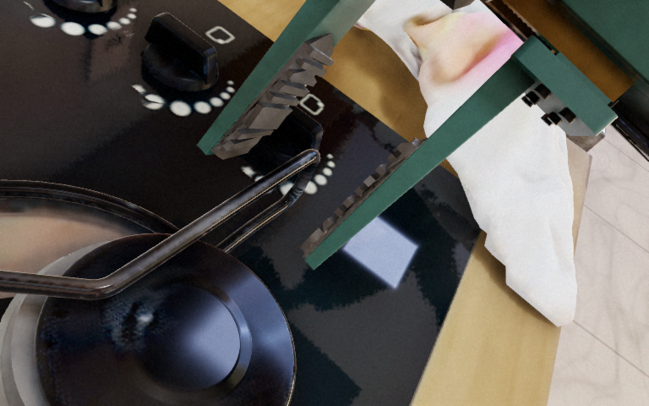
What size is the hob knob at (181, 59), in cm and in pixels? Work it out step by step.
True size ≈ 3.6 cm
Opposite edges: (147, 33), (214, 84)
Size in pixels = √((214 - 147)² + (84 - 33)²) = 84 px
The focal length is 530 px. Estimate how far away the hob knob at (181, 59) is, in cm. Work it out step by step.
Distance = focal length · true size / size in pixels = 530 · 3.6 / 84 = 22.7 cm
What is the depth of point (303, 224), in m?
0.215
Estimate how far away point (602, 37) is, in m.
0.115
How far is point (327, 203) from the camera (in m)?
0.227
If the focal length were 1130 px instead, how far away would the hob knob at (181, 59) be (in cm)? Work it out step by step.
Distance = focal length · true size / size in pixels = 1130 · 3.6 / 84 = 48.4 cm
